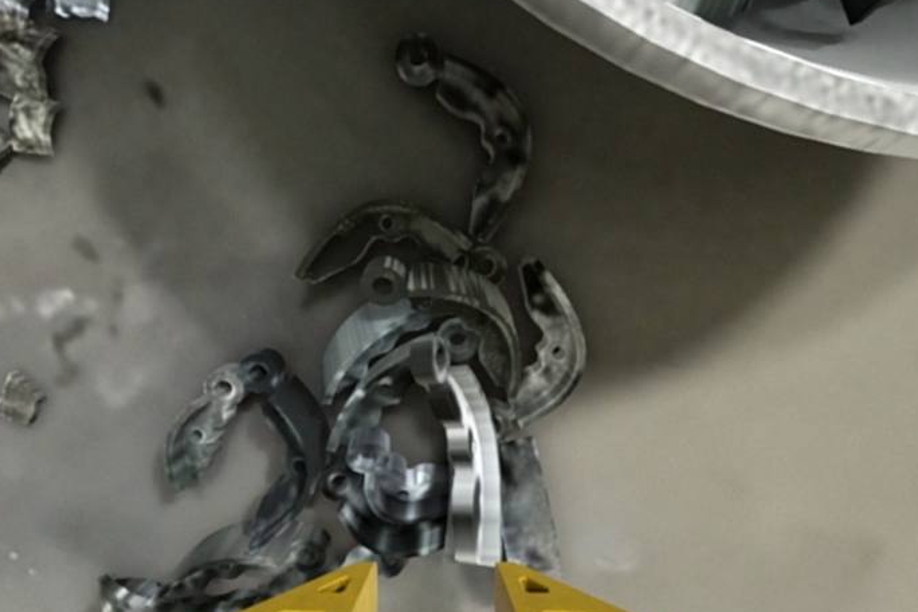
Along the camera's viewing axis, the curved machine component seen at (423, 499) is 16 centimetres out.
As shown by the wrist cam, the gripper reaches the spot at (443, 377) in aim by moving up.
Right now, the curved metal bracket seen at (475, 448) is 6 centimetres from the gripper tips.
